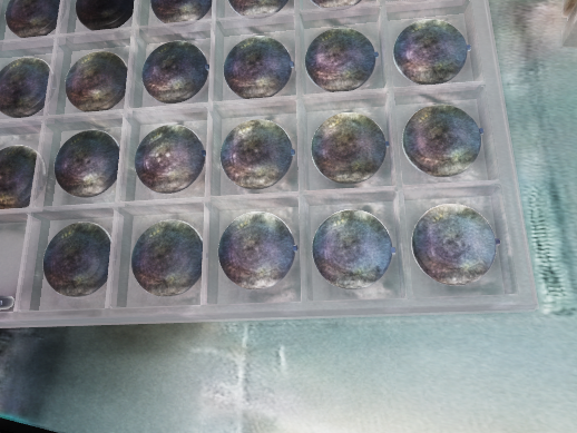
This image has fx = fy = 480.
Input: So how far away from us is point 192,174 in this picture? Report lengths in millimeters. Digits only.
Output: 293
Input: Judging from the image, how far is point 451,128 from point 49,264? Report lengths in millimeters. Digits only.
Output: 252
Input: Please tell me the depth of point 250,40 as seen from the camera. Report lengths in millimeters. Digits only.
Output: 311
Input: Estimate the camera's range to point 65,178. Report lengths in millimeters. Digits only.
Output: 303
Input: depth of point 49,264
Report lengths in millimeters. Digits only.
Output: 290
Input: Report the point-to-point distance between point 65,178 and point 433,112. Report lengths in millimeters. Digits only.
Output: 232
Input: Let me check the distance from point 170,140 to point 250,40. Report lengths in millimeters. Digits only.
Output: 85
